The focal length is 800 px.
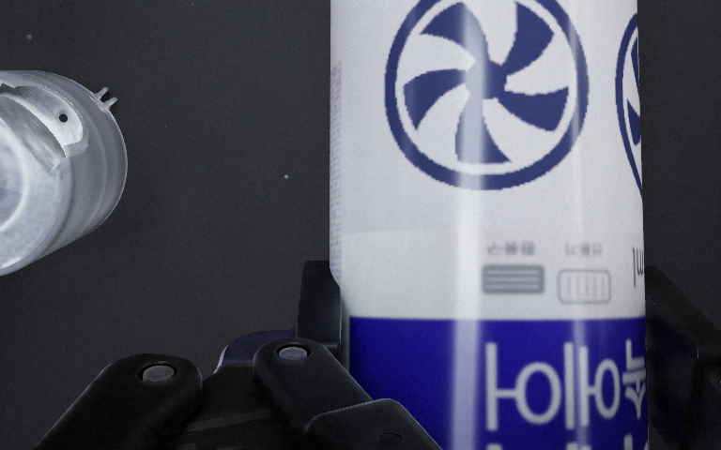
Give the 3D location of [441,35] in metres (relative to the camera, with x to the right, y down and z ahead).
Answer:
(0.014, -0.032, 0.133)

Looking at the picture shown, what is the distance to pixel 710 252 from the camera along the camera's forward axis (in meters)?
0.28

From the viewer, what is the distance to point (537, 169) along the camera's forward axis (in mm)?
130

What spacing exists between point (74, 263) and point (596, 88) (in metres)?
0.20

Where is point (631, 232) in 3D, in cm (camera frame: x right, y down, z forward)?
(4.7, 0.1, 13.9)

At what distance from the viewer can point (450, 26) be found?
0.436ft

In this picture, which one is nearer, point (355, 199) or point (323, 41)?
point (355, 199)

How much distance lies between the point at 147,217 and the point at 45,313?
0.05m

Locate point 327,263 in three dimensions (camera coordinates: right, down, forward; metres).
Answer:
(-0.007, 0.008, 0.157)

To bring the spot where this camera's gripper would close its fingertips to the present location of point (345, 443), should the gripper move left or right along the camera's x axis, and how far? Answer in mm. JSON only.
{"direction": "left", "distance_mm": 25}

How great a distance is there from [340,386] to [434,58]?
58 mm

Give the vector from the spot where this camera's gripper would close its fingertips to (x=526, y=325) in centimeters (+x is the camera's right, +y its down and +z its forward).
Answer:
(0.3, 0.1, -4.1)

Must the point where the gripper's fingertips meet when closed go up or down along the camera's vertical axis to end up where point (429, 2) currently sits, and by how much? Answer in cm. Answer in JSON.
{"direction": "up", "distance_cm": 5.2}

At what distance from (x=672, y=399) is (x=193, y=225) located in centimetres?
17.8

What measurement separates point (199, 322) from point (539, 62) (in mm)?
182

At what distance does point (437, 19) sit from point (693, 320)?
6.7 cm

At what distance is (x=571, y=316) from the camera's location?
0.13 m

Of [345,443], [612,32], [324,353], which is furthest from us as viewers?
[612,32]

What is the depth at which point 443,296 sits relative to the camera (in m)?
0.13

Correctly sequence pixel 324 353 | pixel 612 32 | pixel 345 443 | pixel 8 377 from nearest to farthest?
1. pixel 345 443
2. pixel 324 353
3. pixel 612 32
4. pixel 8 377

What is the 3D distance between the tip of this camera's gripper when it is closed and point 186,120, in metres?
0.14

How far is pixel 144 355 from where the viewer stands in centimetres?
11.5

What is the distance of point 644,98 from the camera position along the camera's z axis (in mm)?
266

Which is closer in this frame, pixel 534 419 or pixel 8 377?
pixel 534 419

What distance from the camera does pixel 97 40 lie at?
0.860ft

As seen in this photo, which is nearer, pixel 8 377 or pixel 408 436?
pixel 408 436

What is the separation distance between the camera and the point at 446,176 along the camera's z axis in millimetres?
131
